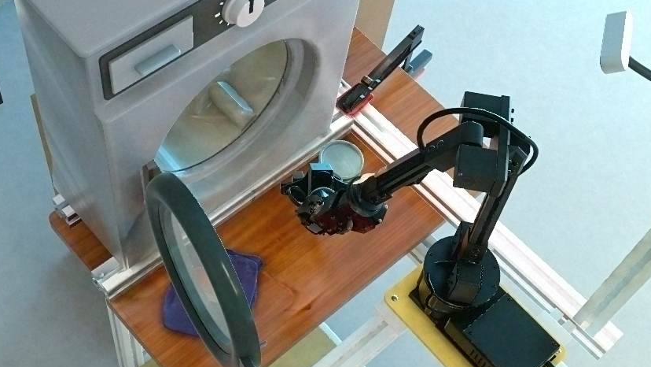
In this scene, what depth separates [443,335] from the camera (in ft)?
3.979

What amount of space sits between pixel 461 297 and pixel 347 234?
0.251 metres

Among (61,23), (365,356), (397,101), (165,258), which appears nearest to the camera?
(61,23)

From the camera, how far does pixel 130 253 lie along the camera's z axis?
3.934ft

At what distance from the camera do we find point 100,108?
0.942 m

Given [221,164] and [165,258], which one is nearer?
[165,258]

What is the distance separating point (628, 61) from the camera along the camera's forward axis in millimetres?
1080

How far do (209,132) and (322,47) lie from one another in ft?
0.724

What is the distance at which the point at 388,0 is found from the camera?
1696 millimetres

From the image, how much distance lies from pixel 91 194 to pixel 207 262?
10.94 inches

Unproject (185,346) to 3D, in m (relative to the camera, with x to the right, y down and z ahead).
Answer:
(-0.187, 0.218, 1.228)

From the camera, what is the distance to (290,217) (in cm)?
134.9

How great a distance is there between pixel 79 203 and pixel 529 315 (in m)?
0.609

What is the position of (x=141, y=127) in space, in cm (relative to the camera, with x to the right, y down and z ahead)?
(-19.9, -6.0, 99.4)

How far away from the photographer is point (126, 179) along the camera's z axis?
1051mm

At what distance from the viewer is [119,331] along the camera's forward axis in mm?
1649

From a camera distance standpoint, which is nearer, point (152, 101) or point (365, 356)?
point (152, 101)

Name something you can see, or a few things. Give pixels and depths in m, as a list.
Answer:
- washing machine door (169, 198): 0.968 m
- washing machine soap drawer (177, 35): 0.936 m
- washing machine dial (246, 8): 0.965 m
